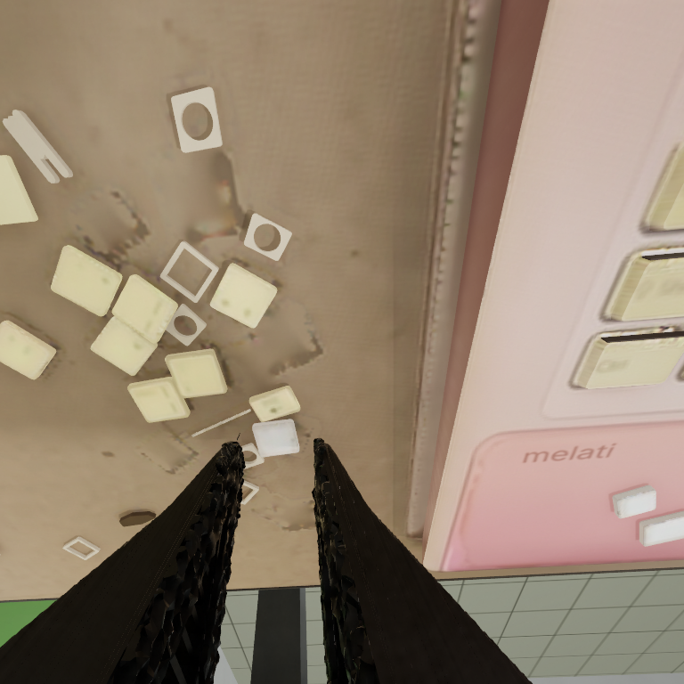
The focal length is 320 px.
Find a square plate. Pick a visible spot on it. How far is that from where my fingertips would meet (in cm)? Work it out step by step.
Where the fingertips would meet: at (277, 457), depth ~ 10.3 cm
Square plate: at (260, 221), depth ~ 7.8 cm
Ahead = object depth - fingertip depth = 7.8 - 10.3 = -2.5 cm
Right of the fingertips ~ -0.3 cm
Down from the fingertips ~ -6.5 cm
Straight-line distance = sqrt(ahead**2 + right**2 + down**2) = sqrt((-2.5)**2 + (-0.3)**2 + (-6.5)**2) = 7.0 cm
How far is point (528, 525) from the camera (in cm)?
11.5
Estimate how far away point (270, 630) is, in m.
0.29
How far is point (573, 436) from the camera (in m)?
0.09
